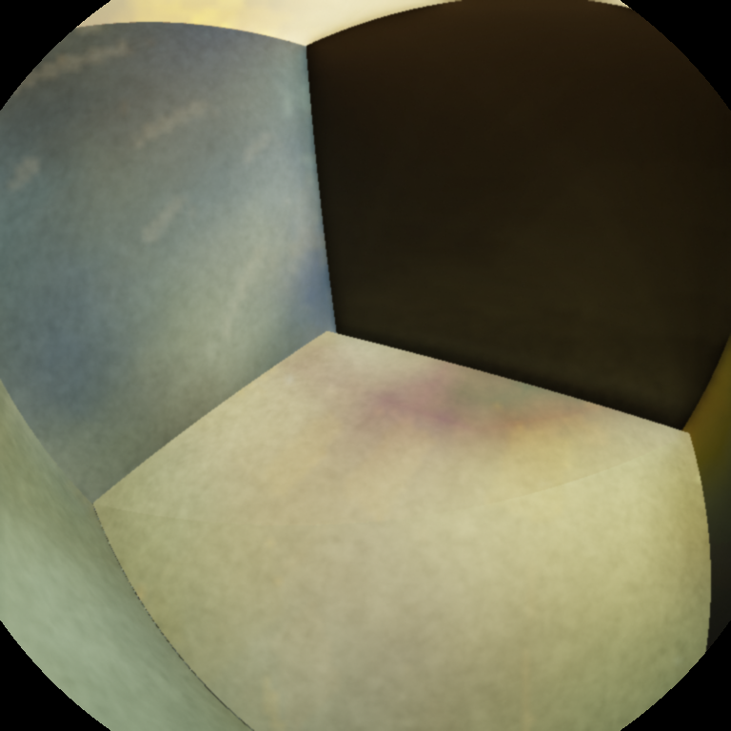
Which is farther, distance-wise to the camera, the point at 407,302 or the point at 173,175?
the point at 407,302

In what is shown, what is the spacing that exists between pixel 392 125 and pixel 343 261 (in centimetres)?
12.0

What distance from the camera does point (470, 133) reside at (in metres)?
0.14

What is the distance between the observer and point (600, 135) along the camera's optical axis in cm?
9.9

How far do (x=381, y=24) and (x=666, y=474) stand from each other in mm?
344

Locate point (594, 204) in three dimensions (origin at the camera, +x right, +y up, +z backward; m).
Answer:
(0.131, 0.092, -0.124)

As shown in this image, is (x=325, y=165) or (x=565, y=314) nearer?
(x=565, y=314)

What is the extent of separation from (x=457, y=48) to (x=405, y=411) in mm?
238

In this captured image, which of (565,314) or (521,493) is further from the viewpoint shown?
(565,314)

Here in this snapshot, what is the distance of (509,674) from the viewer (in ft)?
0.19

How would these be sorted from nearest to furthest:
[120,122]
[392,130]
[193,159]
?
1. [120,122]
2. [193,159]
3. [392,130]

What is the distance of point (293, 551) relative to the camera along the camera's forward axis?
11.3 centimetres

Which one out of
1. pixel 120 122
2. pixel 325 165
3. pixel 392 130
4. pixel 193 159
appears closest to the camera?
pixel 120 122

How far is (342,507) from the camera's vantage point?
0.433 feet

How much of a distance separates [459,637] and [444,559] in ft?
0.11

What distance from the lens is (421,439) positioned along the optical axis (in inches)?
6.50

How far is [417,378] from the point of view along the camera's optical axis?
21.3 cm

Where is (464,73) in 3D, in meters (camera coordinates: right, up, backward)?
(0.061, 0.178, -0.119)

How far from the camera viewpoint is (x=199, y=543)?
114mm

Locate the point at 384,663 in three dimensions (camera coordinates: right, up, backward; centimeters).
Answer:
(0.7, -10.4, -7.1)

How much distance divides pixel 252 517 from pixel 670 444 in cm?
25.5

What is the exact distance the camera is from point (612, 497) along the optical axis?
11.1 centimetres

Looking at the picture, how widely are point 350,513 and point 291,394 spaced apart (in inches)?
4.02
